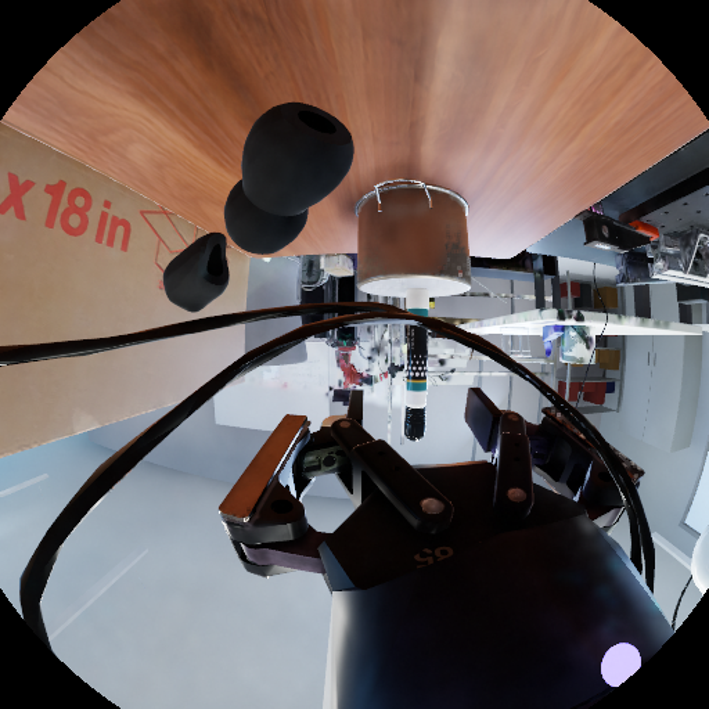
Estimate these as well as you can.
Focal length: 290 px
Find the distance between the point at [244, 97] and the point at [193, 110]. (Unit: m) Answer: 0.027m
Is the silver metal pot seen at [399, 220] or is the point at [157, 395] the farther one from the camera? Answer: The point at [157, 395]
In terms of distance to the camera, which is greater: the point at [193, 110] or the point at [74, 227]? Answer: The point at [74, 227]
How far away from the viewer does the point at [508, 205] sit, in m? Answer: 0.189m
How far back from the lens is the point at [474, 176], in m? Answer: 0.157m
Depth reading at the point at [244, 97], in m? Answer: 0.088m
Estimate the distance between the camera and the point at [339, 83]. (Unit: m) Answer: 0.086m
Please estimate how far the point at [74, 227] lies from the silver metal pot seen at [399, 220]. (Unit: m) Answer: 0.216m
